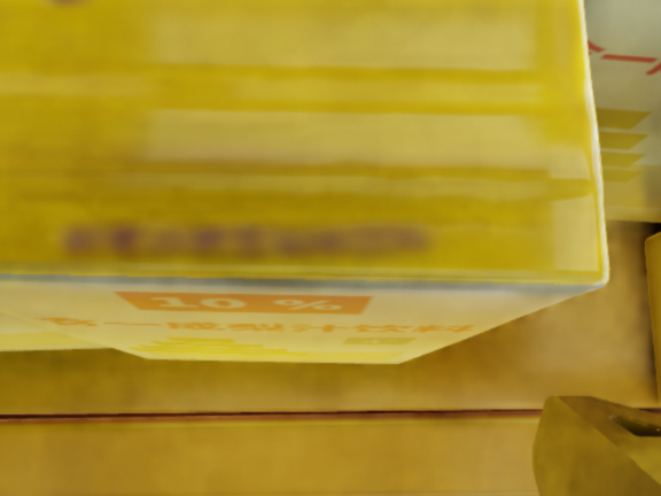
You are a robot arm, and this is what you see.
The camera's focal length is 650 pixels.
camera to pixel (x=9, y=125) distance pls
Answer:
6 centimeters
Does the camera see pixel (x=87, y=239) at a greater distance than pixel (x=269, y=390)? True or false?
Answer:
False
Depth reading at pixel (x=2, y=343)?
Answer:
13 centimeters
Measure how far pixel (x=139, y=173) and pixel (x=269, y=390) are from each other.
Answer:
11 centimeters
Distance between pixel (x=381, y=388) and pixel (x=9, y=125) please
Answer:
12 centimeters
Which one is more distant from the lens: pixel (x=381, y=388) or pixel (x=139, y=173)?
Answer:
Pixel (x=381, y=388)
